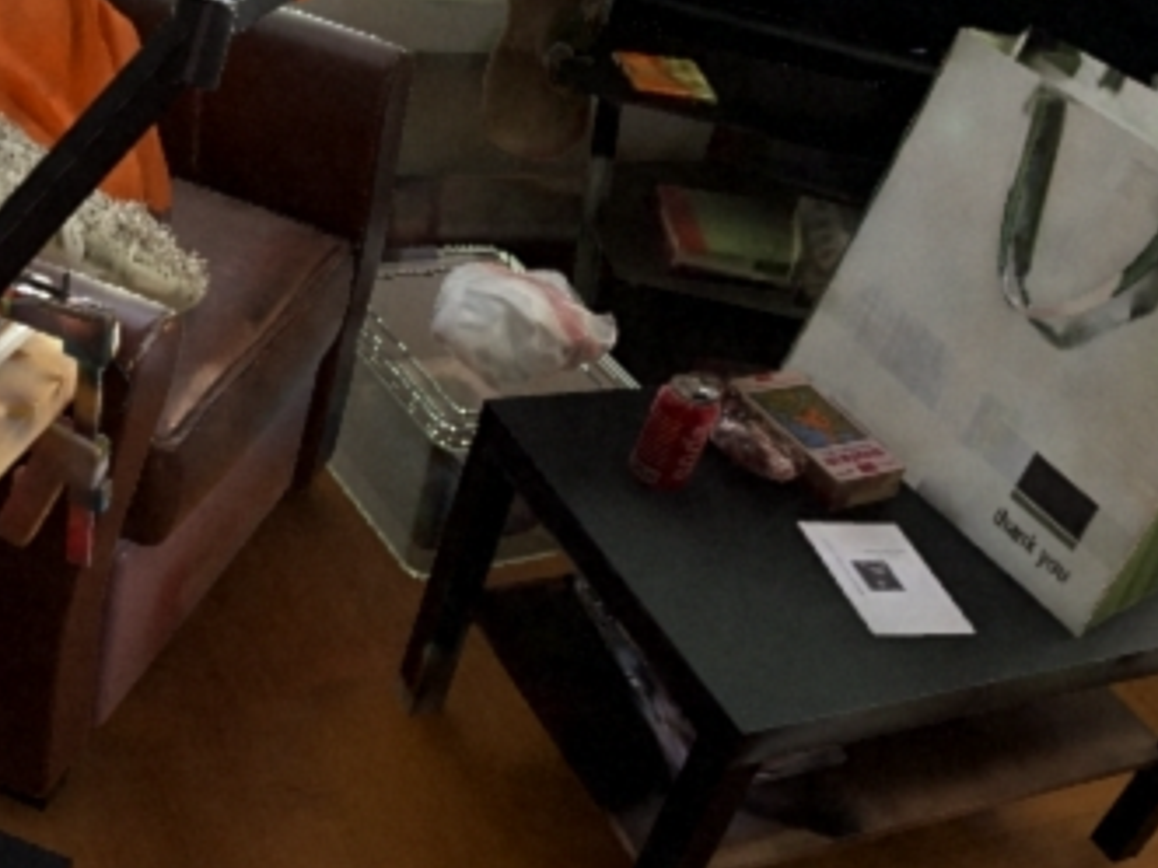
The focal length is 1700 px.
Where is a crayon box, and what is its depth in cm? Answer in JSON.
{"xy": [858, 467], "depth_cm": 194.1}
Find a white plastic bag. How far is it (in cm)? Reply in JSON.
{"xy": [491, 341], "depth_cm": 226.1}
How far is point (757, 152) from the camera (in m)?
2.965
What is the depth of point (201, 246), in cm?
198.4
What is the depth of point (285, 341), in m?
1.969
